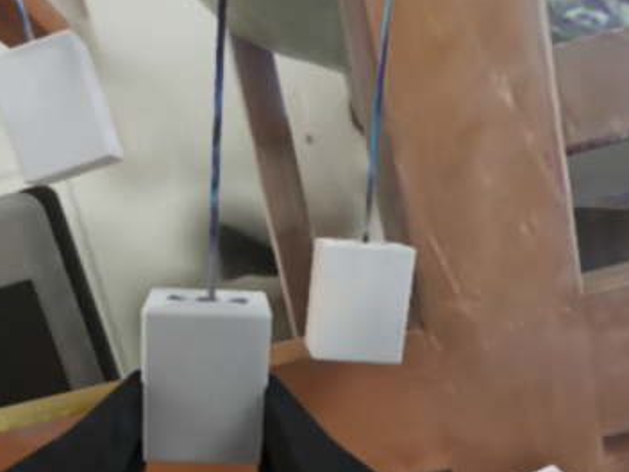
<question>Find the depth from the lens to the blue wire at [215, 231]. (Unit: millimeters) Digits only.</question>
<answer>105</answer>
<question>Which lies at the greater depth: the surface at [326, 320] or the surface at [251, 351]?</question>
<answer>surface at [326, 320]</answer>
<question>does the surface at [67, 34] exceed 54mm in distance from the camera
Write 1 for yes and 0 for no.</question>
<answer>1</answer>
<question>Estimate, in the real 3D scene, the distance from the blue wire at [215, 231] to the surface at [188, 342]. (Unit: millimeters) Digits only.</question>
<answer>23</answer>
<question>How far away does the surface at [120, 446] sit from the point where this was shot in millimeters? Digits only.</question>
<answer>77</answer>
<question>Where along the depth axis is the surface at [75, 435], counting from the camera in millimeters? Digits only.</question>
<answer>71</answer>
